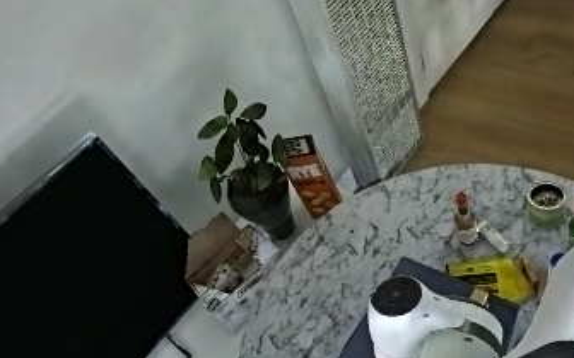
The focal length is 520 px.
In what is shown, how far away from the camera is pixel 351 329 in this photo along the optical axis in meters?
1.200

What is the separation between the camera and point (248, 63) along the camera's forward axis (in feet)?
5.797

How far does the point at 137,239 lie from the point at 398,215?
2.248 ft

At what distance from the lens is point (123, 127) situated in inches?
59.60

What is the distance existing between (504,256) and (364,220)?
0.377 metres

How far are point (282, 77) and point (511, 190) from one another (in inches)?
36.97

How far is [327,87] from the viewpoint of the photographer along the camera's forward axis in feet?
6.724

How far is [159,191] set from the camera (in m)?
1.671

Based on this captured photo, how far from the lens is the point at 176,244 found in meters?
1.437

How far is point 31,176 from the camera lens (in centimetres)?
137.4

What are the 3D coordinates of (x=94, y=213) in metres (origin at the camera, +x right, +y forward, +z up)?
(-0.446, 1.259, -0.086)

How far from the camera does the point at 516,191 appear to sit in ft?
4.191

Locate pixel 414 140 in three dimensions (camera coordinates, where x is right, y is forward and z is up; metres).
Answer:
(0.624, 2.440, 0.180)

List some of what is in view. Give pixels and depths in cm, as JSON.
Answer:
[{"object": "carton", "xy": [245, 261], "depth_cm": 158.7}, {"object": "potted plant", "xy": [269, 200], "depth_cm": 143.5}]
